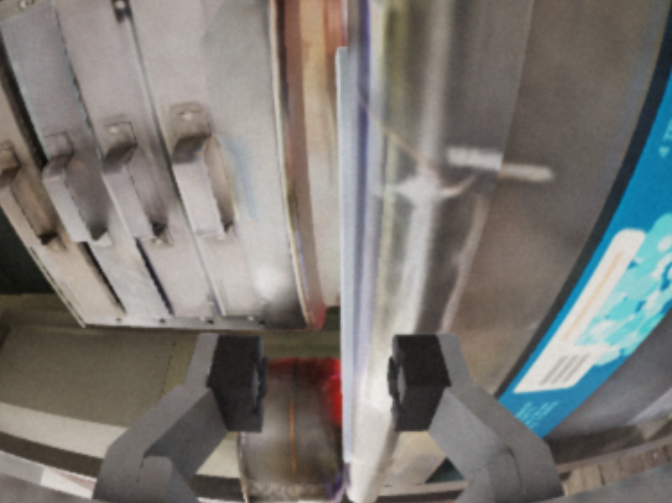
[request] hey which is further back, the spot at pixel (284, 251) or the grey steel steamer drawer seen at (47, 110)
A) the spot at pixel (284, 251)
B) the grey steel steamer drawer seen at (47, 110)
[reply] A
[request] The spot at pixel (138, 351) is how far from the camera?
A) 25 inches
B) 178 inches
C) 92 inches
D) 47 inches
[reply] D
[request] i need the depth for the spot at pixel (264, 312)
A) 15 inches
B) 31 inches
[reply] A
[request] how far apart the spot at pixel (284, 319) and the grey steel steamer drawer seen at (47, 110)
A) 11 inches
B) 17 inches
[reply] A
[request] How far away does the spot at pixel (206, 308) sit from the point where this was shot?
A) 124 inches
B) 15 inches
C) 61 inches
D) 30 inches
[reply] B
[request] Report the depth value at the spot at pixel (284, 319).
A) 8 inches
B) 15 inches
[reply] B
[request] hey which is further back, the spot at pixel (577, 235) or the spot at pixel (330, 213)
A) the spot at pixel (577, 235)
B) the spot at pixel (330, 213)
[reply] B
